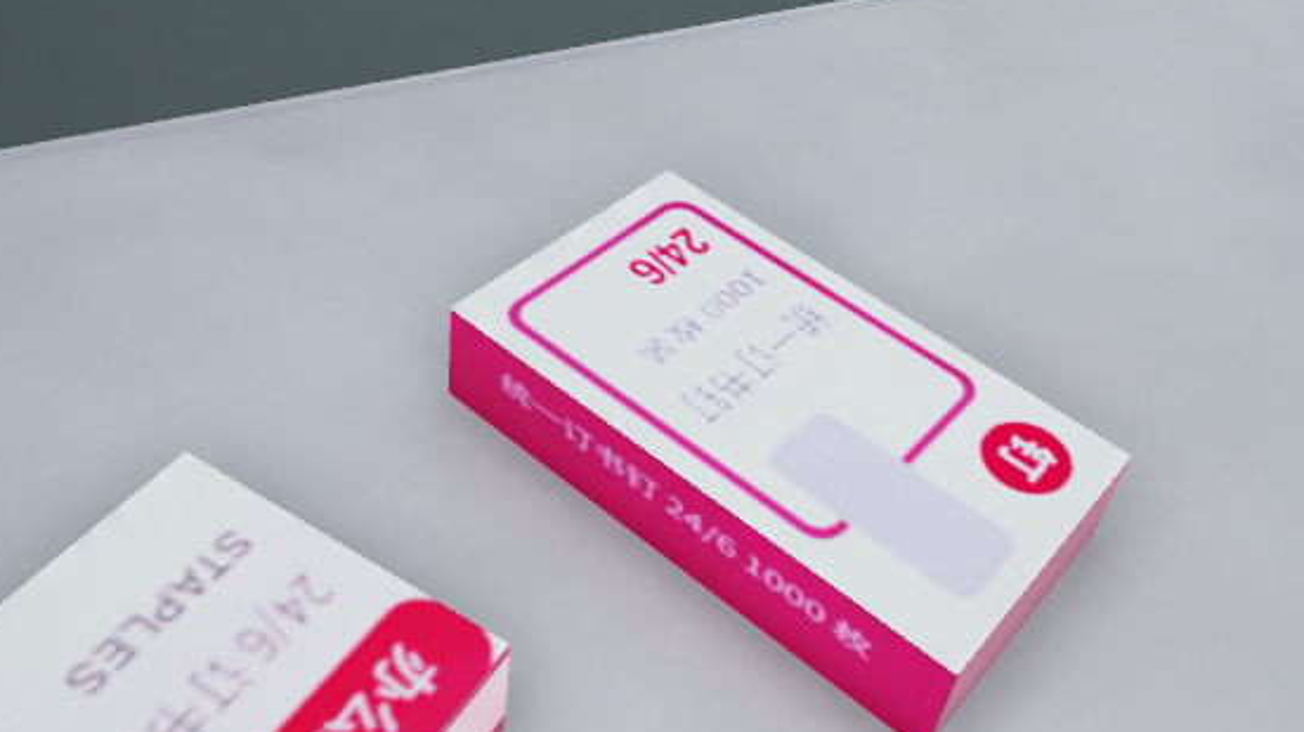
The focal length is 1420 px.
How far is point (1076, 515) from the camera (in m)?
0.15
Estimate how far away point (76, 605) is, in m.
0.12
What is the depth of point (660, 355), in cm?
15.7
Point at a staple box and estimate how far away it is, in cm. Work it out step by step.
Location: (657, 404)
Edges: (550, 243), (1034, 610)
Span in the image = √((1034 − 550)² + (610 − 243)²) = 607 px
Real span ≈ 6.9 cm
Depth = focal length × real span / span in the image = 1420 × 6.9 / 607 = 16.1 cm
